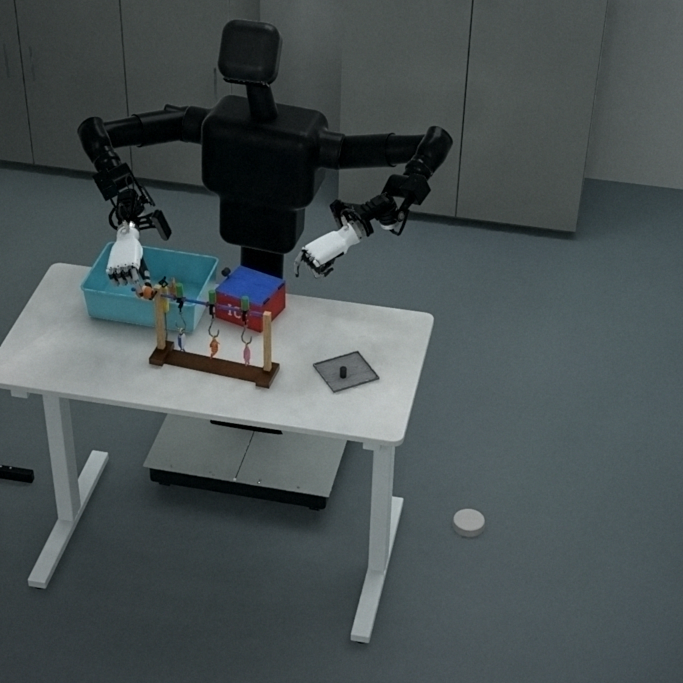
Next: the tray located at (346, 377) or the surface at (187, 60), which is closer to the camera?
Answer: tray located at (346, 377)
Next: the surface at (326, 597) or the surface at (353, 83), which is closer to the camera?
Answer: surface at (326, 597)
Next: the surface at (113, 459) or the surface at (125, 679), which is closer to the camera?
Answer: surface at (125, 679)
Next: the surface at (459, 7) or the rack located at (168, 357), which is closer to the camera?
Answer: rack located at (168, 357)
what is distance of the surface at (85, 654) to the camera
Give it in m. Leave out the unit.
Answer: 4.0
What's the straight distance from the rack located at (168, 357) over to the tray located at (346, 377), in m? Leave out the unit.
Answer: 0.5
